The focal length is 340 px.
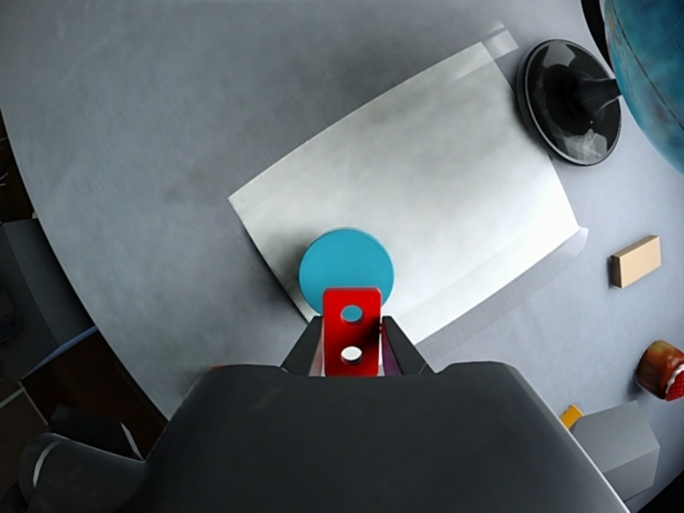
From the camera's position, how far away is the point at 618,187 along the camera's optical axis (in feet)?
0.682

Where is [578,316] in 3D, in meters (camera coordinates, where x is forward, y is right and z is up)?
(0.228, 0.193, -0.049)

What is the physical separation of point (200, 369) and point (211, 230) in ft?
0.359

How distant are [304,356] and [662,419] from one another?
1.554 feet

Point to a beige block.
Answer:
(644, 254)

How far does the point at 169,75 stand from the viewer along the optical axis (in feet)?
0.644

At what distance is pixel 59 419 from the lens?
66 mm

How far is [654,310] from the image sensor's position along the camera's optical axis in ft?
0.748

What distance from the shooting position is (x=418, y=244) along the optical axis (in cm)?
21.8

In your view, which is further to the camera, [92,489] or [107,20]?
[107,20]

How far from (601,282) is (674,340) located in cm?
16.4

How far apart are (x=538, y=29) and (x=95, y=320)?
1.392 feet

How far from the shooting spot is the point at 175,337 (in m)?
0.232

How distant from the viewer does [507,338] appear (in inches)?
9.09

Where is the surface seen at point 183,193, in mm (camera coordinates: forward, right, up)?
(212, -108, 43)

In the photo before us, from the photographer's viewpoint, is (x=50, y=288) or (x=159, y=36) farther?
(x=50, y=288)

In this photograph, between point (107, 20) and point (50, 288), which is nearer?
point (107, 20)

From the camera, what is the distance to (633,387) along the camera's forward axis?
24.4cm

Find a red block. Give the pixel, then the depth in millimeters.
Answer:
(340, 338), 150 millimeters
